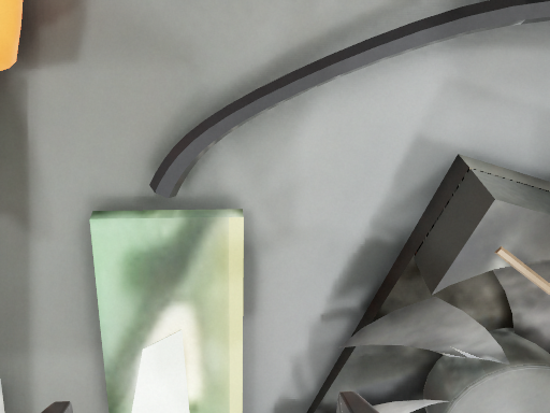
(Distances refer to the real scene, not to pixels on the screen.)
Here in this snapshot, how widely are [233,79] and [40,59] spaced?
0.035m

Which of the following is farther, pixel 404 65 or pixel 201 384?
pixel 201 384

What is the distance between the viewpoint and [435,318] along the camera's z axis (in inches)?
5.20

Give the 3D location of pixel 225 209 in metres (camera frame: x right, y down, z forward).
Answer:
(-0.010, 0.001, 0.135)

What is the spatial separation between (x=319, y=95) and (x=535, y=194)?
0.046 metres

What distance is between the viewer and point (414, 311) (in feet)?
0.429

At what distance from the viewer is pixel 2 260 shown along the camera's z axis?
13.6 cm

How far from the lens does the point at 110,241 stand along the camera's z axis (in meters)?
0.131

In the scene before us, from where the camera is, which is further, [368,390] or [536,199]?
[368,390]

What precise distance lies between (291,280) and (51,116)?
0.060m

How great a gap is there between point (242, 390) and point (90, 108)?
0.232 ft

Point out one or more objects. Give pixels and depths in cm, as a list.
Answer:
- green ram stick [194, 332]: 14.2 cm
- black cable [360, 59]: 11.5 cm

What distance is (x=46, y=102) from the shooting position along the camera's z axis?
0.404ft

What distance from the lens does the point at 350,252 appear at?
14.2cm

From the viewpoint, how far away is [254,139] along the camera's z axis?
13.0cm

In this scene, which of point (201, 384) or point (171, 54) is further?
point (201, 384)

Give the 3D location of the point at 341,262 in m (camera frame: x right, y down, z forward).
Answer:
(0.014, 0.012, 0.143)

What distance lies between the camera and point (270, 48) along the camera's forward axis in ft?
0.402
